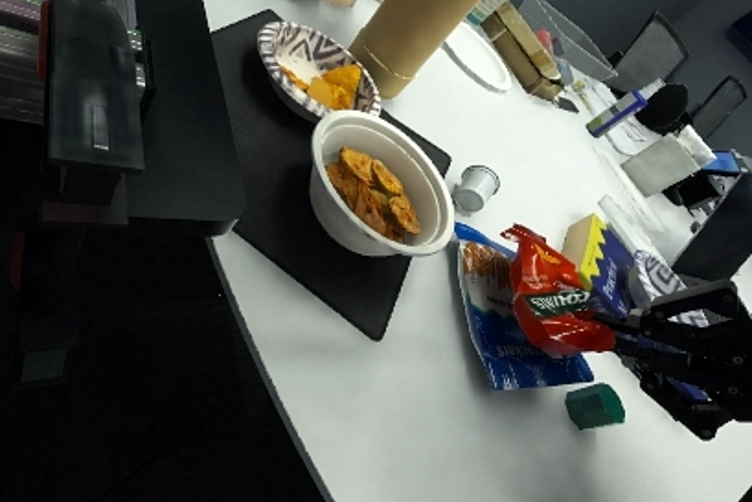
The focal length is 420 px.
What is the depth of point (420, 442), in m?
0.320
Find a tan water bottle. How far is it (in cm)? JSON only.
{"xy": [396, 43], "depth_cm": 51.0}
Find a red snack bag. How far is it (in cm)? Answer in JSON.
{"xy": [543, 304], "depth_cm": 36.9}
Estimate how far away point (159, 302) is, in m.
0.995
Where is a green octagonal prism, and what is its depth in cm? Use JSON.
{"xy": [580, 403], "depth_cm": 43.3}
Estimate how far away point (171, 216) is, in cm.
19.4
